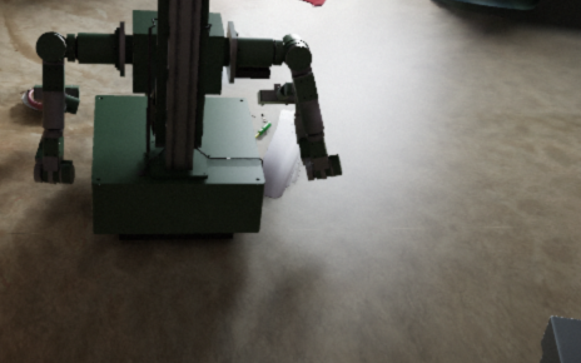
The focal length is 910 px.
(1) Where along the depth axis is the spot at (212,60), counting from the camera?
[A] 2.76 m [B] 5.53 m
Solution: A
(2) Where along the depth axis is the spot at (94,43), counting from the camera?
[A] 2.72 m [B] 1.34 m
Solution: A
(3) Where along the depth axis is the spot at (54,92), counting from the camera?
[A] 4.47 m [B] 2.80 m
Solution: B
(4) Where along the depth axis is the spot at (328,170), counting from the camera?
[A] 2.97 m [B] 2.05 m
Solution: A
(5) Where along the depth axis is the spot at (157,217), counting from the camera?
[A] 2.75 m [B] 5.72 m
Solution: A
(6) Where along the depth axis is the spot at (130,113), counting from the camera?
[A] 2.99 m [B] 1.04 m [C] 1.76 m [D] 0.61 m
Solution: A
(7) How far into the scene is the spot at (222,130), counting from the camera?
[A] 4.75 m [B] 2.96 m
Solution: B
